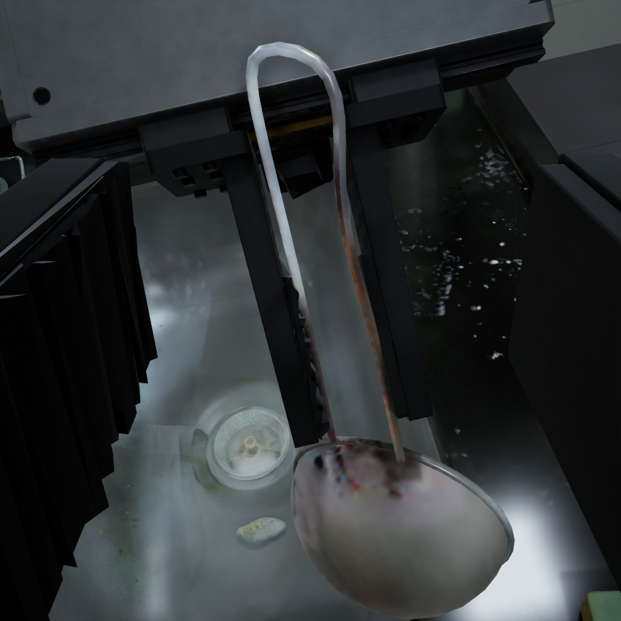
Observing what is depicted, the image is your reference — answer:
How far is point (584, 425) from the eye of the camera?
0.06 m

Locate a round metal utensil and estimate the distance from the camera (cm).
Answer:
(390,503), 18.7 cm

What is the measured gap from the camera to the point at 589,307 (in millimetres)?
63

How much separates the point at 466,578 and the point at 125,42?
0.17m

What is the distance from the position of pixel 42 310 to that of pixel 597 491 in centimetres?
5.3

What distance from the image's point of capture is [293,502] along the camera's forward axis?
0.21 meters

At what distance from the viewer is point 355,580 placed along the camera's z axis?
196 mm

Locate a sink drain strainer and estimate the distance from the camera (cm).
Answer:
(286,427), 59.1 cm

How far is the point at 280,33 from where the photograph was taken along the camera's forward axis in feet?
0.54

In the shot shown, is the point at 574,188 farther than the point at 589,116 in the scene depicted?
No

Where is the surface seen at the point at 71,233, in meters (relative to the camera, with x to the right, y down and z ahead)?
(-0.023, -0.007, 0.062)

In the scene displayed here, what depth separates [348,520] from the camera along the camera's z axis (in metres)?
0.19

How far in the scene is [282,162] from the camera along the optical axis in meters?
0.22

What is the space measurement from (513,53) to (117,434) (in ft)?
0.49

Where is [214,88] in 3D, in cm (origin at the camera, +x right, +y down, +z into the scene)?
(-2.4, -5.6, 16.6)

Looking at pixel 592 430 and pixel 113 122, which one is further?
pixel 113 122

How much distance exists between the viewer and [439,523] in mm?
186

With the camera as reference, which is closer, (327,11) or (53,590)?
(53,590)
